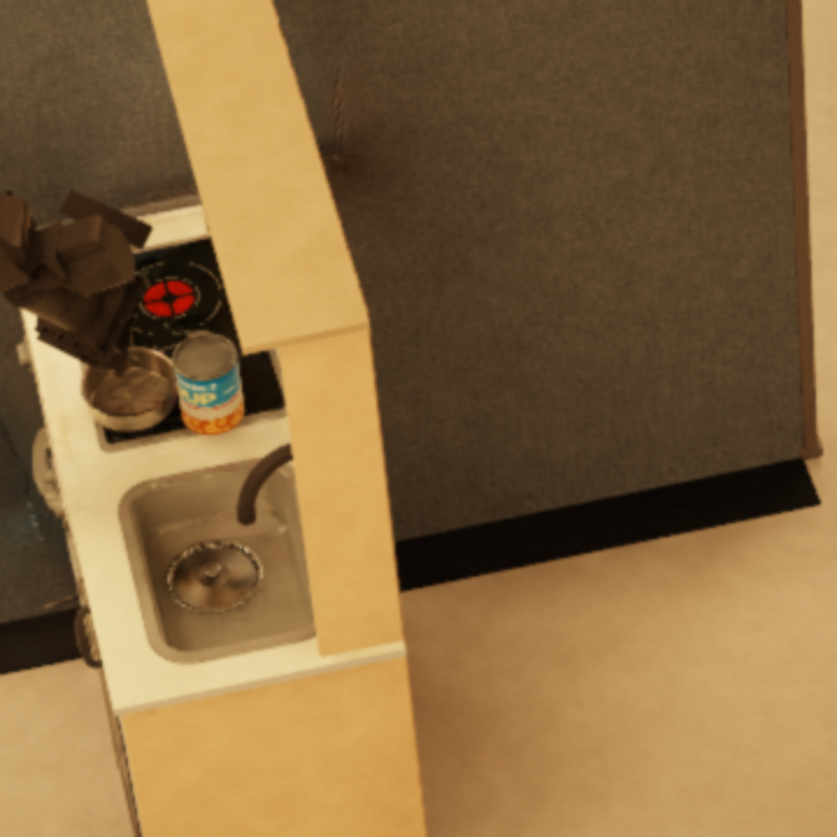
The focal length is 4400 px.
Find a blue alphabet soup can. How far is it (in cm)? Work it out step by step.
Location: (215, 410)
Opposite edges: (181, 404), (241, 395)
Size in the image = sqrt((241 - 181)^2 + (404 - 395)^2) = 61 px
Actual size: about 5.9 cm
Distance from the camera = focal length * actual size / size in the image = 4400 * 5.9 / 61 = 425.6 cm
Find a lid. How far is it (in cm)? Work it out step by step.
Location: (226, 589)
Opposite edges: (165, 576), (262, 576)
Size in the image = 262 - 165 = 97 px
Actual size: about 9.6 cm
Distance from the camera = focal length * actual size / size in the image = 4400 * 9.6 / 97 = 435.5 cm
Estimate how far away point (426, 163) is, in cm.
478.9
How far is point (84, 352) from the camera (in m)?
4.309
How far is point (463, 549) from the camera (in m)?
5.120
